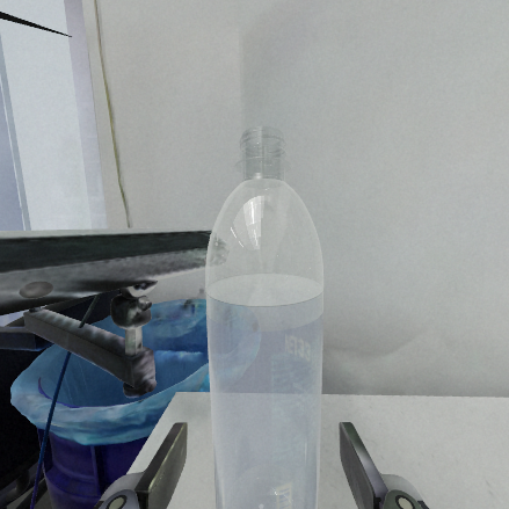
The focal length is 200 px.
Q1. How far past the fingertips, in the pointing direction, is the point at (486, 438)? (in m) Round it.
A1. 0.11m

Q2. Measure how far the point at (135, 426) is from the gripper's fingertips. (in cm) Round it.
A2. 33cm

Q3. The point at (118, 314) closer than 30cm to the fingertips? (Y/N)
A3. Y

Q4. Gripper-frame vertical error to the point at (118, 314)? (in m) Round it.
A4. 0.06m up

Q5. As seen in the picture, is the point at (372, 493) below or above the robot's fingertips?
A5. below

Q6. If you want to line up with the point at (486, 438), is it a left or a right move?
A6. right

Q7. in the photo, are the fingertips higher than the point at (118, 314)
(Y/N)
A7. N

